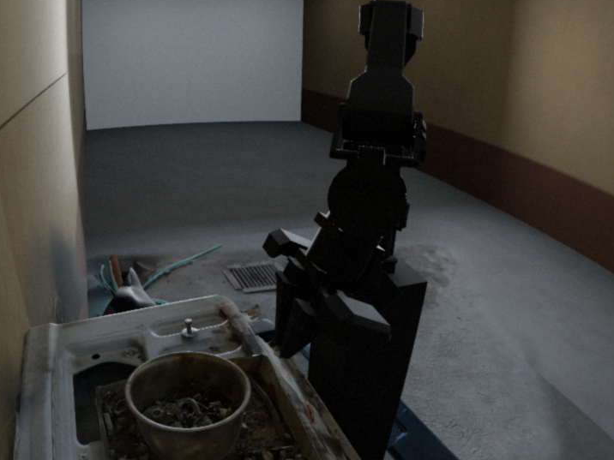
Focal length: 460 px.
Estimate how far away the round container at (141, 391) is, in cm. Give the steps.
Physical size ≈ 13.2 cm
Opposite edges: (124, 388), (241, 424)
Size in pixels = sqrt((241 - 124)^2 + (424 - 388)^2) = 122 px
Distance from the camera = focal length * physical size / size in pixels = 460 * 13.2 / 122 = 49.8 cm
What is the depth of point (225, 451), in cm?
47.8
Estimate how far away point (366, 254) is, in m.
0.41
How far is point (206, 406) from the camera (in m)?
0.54
